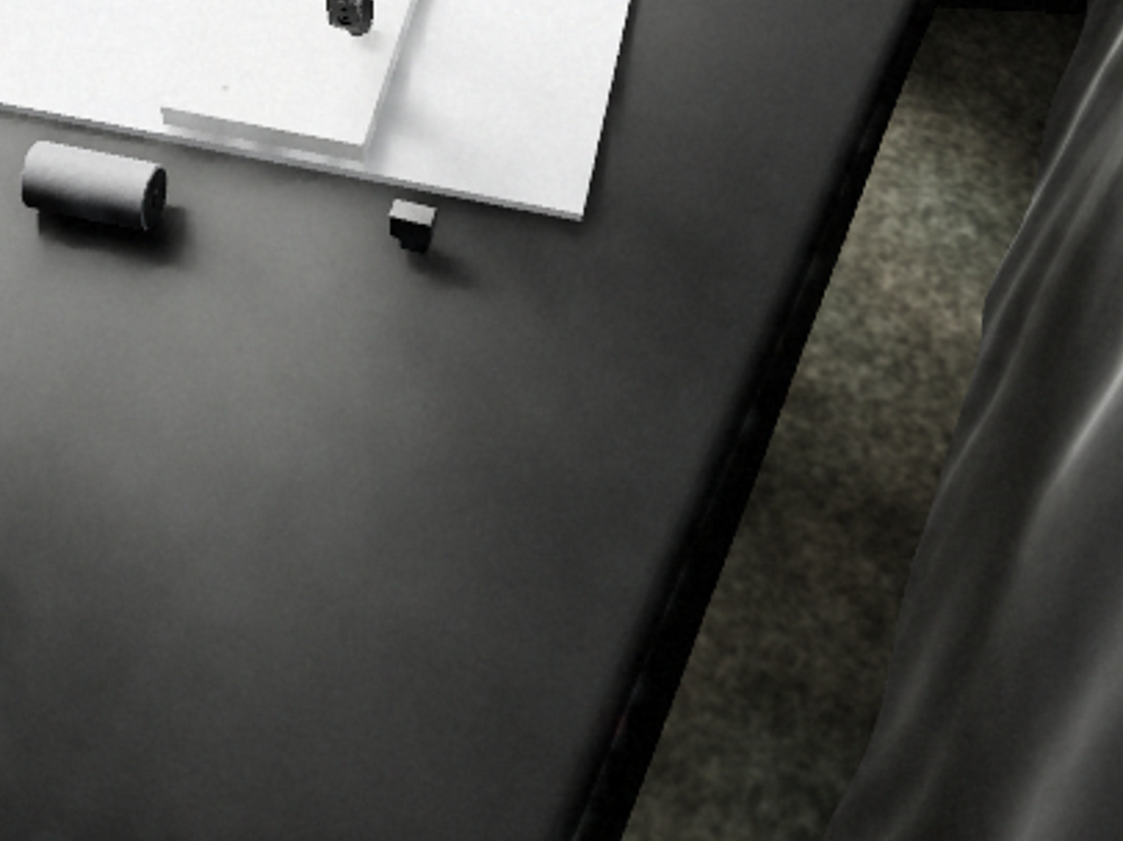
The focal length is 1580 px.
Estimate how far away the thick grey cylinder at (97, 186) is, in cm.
71.4
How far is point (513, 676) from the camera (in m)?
0.67
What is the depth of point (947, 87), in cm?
190.9
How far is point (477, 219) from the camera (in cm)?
79.7
